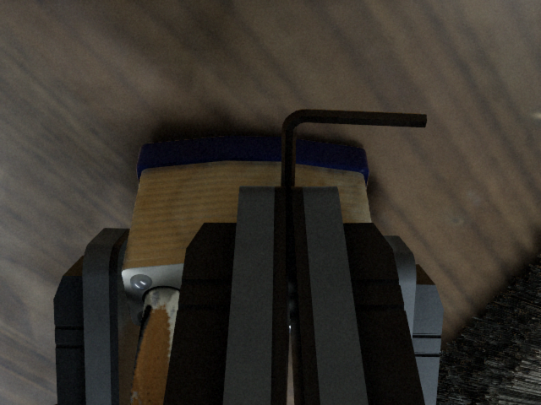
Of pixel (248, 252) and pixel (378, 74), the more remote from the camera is pixel (378, 74).
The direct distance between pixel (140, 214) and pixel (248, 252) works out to 53 mm.
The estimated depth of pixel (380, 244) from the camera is 88 mm.
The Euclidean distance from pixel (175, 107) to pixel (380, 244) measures 69 mm.
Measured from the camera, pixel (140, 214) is 130 mm away.
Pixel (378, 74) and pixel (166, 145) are 49 mm apart.
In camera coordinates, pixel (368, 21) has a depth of 125 mm.
